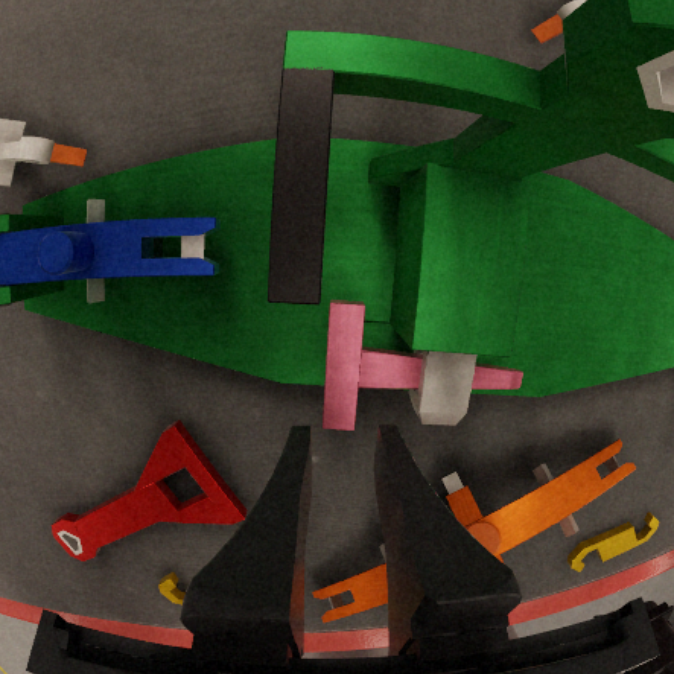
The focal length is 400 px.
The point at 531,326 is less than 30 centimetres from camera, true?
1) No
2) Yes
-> 2
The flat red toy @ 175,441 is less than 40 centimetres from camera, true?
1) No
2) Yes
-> 2
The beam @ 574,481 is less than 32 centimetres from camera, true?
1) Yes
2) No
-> 1
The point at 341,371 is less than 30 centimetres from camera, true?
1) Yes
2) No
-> 1
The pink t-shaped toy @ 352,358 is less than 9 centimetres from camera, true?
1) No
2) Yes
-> 1
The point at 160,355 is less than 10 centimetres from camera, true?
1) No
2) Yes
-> 1
